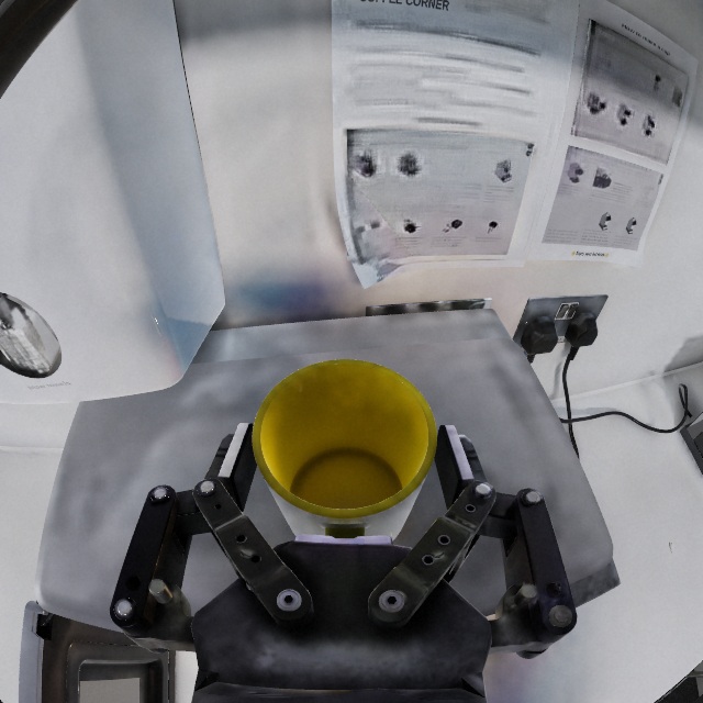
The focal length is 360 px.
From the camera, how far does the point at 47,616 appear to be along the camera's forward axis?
0.448ft

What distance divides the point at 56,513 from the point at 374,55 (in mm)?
417

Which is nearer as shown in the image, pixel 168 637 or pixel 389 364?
pixel 168 637

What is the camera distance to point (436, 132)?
0.240 metres

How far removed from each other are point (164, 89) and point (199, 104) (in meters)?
0.046

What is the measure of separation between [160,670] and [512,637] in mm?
423

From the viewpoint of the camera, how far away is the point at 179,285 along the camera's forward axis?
214 millimetres

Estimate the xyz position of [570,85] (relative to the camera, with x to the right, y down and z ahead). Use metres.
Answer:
(0.190, -0.232, 0.206)

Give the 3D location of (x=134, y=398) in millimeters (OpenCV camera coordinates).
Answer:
(-191, 41, 272)

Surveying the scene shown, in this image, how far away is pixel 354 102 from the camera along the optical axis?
21.8cm

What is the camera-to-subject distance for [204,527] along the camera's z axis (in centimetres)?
11.6

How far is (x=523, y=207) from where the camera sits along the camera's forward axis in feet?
0.975

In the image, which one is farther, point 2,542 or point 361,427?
point 2,542

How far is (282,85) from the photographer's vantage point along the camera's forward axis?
7.94 inches

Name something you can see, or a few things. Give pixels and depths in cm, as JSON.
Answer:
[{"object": "mug", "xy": [343, 456], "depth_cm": 23.7}, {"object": "socket", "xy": [543, 303], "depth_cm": 39.2}, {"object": "power plug", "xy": [537, 331], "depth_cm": 40.5}]

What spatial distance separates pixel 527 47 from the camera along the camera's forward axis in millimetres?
185

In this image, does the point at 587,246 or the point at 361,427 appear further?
the point at 587,246

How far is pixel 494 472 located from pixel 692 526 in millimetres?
571
